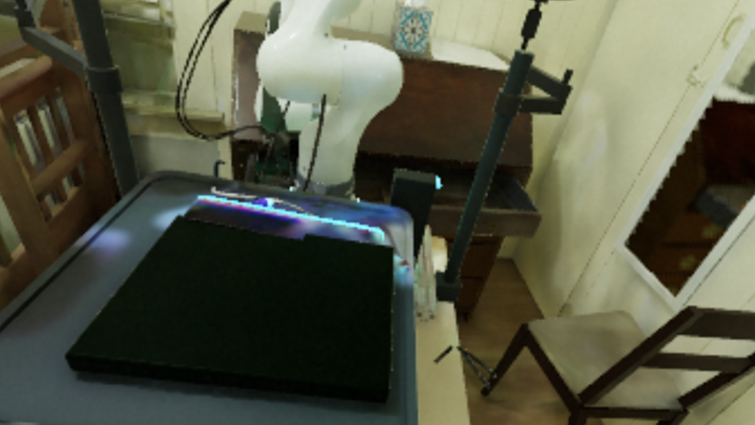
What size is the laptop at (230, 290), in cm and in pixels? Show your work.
Physical size: about 27.3 cm
Endpoints: (126, 280), (393, 308)
Size in pixels = sqrt((393 - 126)^2 + (308 - 280)^2) = 268 px
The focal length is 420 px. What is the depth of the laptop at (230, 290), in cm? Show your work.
Distance from the camera = focal length * physical size / size in pixels = 420 * 27.3 / 268 = 42.8 cm
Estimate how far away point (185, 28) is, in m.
1.47
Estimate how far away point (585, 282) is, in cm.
182.3
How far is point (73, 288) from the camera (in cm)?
43.0
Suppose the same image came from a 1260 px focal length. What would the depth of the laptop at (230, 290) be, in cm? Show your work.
Distance from the camera = focal length * physical size / size in pixels = 1260 * 27.3 / 268 = 128.4 cm
